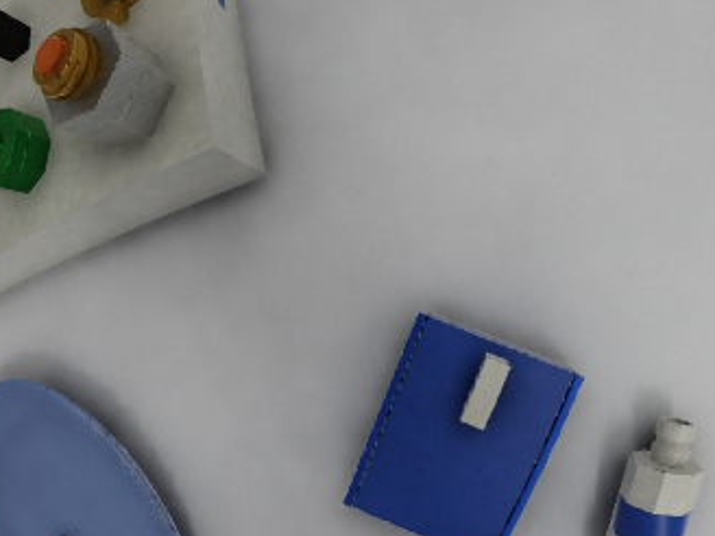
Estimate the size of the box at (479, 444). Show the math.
Physical size ≈ 6.0 cm
Edges: (381, 405), (542, 469)
Size in pixels = √((542 − 381)² + (469 − 405)²) = 173 px
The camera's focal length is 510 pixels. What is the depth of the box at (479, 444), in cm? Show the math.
Depth = focal length × physical size / size in pixels = 510 × 6.0 / 173 = 17.7 cm
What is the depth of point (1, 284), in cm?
20.6
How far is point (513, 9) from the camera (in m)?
0.19
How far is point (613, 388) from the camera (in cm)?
18.5
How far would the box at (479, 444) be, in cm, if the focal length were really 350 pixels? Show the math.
Depth = focal length × physical size / size in pixels = 350 × 6.0 / 173 = 12.1 cm
